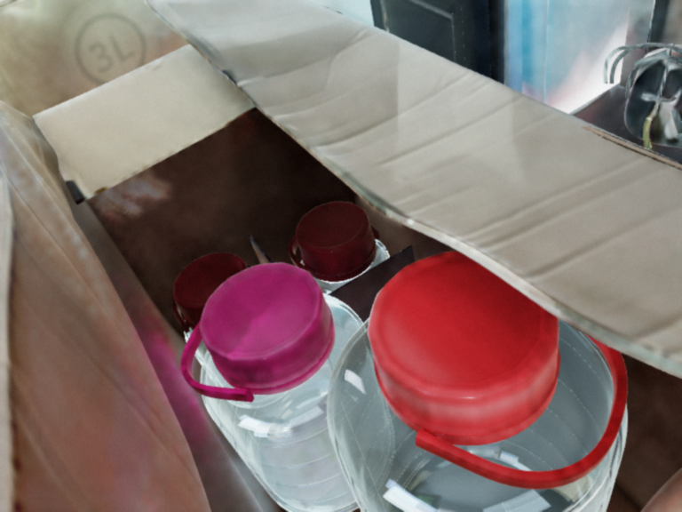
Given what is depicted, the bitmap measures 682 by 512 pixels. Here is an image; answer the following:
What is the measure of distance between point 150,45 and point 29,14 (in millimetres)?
125

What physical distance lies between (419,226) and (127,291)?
0.302 metres

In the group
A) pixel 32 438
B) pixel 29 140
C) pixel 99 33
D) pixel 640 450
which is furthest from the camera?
pixel 99 33

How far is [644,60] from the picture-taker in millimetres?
1589

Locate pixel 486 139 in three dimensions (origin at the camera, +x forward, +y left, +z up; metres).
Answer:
(0.351, -0.088, 0.071)

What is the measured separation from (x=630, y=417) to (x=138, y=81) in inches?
20.36

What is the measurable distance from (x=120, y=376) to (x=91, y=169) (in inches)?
13.09

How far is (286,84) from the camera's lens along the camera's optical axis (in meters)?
0.443

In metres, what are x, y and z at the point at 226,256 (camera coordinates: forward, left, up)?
(0.649, 0.130, -0.001)

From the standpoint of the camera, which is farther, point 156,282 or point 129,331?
point 156,282

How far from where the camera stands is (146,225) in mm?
627

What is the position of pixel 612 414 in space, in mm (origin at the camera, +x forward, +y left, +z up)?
(311, -146, -86)

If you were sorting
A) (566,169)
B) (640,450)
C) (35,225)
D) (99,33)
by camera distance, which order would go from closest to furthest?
(35,225) < (566,169) < (640,450) < (99,33)

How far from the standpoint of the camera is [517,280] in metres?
0.236

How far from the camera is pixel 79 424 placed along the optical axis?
126 millimetres

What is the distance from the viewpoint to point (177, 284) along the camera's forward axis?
632mm

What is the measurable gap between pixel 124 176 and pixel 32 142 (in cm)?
7.0

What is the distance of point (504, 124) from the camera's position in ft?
1.172

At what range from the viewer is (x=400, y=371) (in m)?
0.304

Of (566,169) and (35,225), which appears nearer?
(35,225)

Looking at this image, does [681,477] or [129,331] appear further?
[681,477]

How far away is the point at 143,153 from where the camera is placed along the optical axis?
0.459m

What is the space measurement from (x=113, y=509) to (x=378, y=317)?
22.8 centimetres
